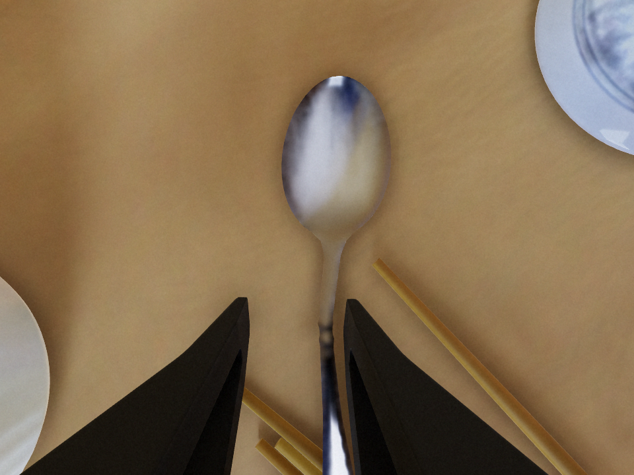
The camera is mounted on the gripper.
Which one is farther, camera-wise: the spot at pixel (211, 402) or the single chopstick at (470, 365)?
The single chopstick at (470, 365)
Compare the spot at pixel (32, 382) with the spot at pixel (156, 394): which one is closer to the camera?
The spot at pixel (156, 394)
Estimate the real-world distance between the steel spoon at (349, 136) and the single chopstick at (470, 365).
Approx. 0.087 metres
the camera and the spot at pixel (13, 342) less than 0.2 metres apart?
Yes
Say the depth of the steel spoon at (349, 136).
Approx. 0.129 metres
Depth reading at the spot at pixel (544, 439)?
Approx. 0.116 metres
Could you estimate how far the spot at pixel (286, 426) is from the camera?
Approx. 0.125 metres
